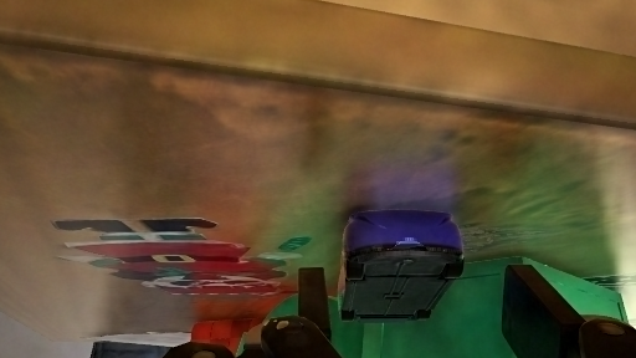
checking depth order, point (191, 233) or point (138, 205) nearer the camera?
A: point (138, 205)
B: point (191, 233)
A: point (138, 205)
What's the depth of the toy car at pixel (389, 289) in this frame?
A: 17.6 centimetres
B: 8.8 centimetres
A: 17.6 centimetres
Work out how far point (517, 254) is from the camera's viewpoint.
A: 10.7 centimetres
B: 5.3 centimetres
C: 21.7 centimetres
C: 21.7 centimetres
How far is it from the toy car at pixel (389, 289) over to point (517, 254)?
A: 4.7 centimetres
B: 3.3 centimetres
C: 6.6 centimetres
C: 6.6 centimetres
